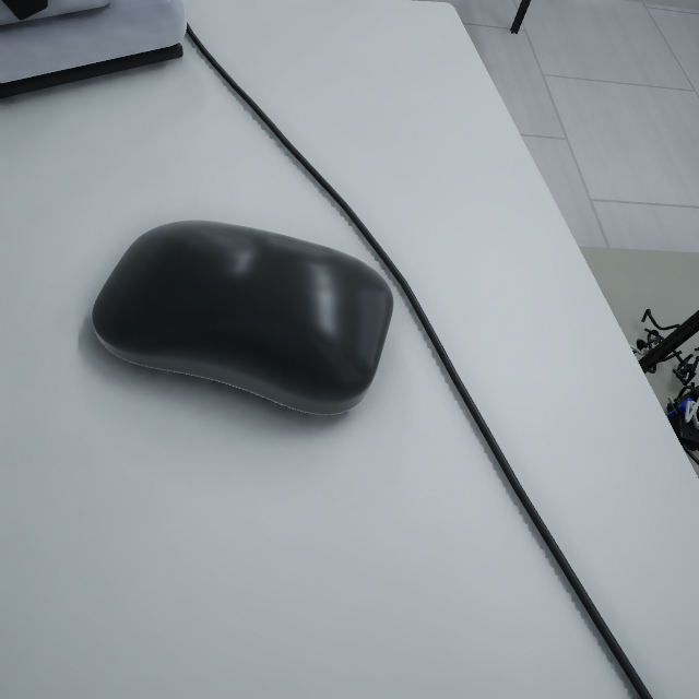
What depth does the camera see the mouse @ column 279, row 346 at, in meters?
about 0.182 meters
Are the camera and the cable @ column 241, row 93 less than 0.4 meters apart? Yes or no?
yes
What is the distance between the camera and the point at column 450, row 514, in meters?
about 0.194 meters
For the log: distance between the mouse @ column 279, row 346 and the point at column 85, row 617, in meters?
about 0.096 meters
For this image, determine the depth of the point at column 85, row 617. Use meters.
about 0.163 meters
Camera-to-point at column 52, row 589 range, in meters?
about 0.165 meters
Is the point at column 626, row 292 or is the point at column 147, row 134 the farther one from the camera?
the point at column 626, row 292
